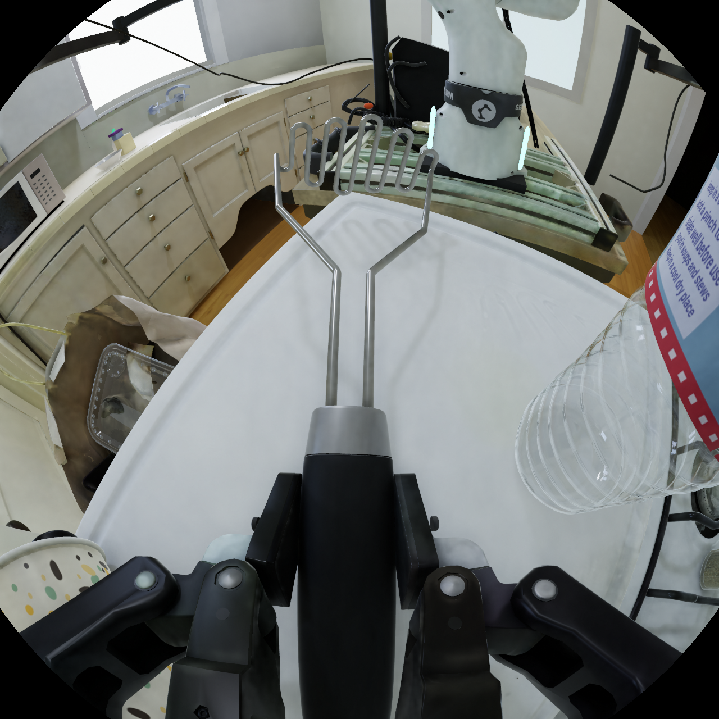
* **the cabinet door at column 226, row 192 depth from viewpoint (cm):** 130.5
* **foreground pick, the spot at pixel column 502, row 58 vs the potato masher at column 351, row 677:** potato masher at column 351, row 677
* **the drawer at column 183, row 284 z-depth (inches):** 51.9
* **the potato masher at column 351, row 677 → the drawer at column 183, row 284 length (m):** 1.619
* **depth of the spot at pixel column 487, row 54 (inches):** 8.3
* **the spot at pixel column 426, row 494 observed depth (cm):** 11.8
